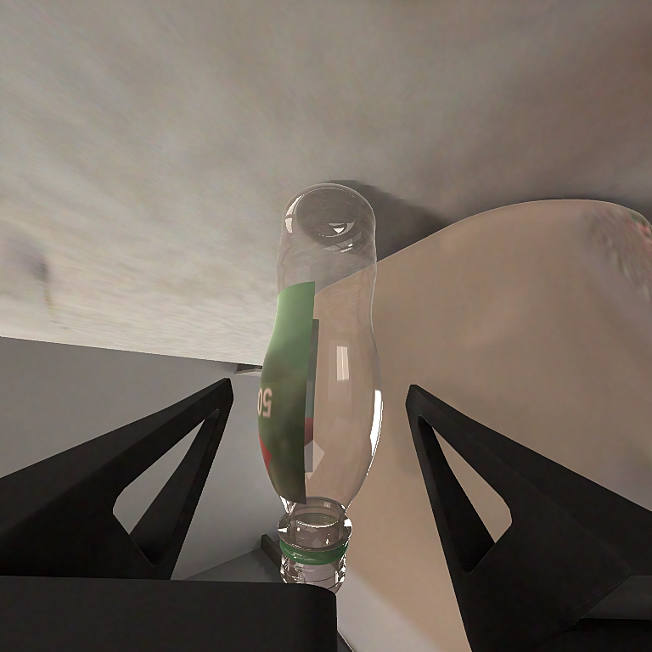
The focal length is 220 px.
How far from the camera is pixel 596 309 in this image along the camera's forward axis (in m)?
0.102

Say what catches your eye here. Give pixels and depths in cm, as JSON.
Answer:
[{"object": "clear plastic bottle", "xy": [315, 450], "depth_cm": 8.3}]

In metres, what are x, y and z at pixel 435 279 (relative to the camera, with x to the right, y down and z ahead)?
(0.071, -0.030, 0.142)

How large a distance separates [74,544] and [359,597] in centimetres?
16.9

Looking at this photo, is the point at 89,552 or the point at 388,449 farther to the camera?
the point at 388,449

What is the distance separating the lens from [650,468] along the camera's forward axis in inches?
3.29

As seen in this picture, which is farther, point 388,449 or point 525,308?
point 388,449

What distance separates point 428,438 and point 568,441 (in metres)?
0.056

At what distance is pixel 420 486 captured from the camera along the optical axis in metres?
0.123

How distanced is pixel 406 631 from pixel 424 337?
6.05 inches

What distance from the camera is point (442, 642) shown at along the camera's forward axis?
0.336 ft

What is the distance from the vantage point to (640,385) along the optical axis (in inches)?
3.55

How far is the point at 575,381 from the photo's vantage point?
0.314 ft

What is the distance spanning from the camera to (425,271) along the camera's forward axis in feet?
0.489

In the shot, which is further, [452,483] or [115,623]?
[452,483]

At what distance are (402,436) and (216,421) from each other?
0.106 m

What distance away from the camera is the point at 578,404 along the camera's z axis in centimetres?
9.3

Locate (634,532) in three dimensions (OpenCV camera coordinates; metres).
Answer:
(0.053, 0.036, 0.038)
